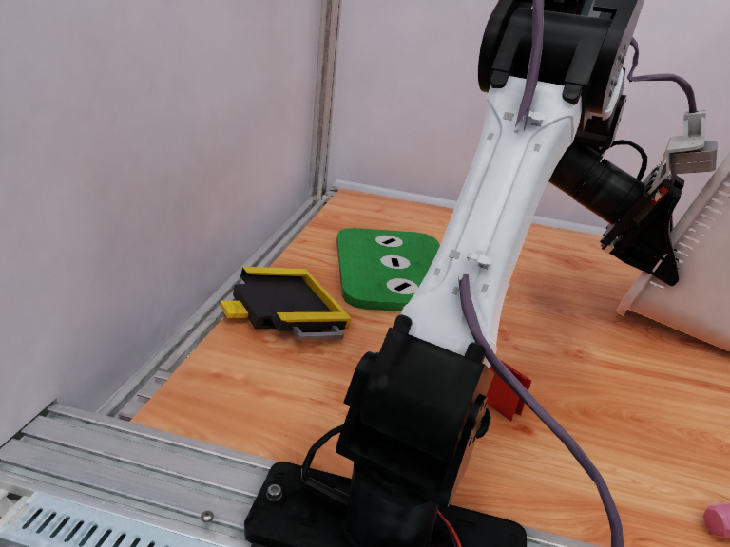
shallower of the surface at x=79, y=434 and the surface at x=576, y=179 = the surface at x=79, y=434
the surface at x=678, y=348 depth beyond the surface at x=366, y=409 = 34 cm
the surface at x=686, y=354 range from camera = 70 cm
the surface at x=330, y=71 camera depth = 104 cm
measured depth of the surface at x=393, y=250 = 85 cm
